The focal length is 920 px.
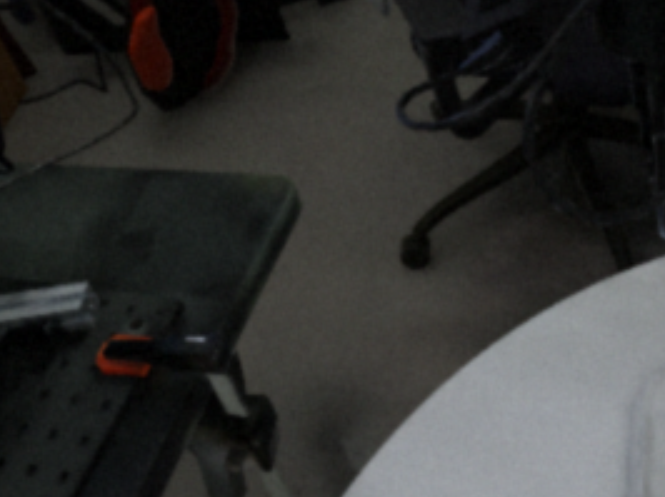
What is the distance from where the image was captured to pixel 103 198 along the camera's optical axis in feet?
2.616

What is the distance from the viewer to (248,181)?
2.503 ft

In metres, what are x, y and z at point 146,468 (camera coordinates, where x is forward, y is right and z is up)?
(0.602, -0.115, -0.134)

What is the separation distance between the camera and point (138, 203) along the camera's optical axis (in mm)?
780

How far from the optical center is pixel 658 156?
1.517 ft

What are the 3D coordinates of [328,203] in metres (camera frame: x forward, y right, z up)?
(1.986, -0.008, 0.101)

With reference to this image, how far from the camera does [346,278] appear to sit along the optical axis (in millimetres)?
1829

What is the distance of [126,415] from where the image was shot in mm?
634

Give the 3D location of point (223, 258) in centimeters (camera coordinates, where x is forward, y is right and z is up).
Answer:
(70.9, -8.2, -0.6)

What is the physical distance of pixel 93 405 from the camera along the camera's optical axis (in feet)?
2.085

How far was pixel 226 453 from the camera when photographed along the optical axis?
2.241ft

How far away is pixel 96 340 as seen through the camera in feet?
2.214
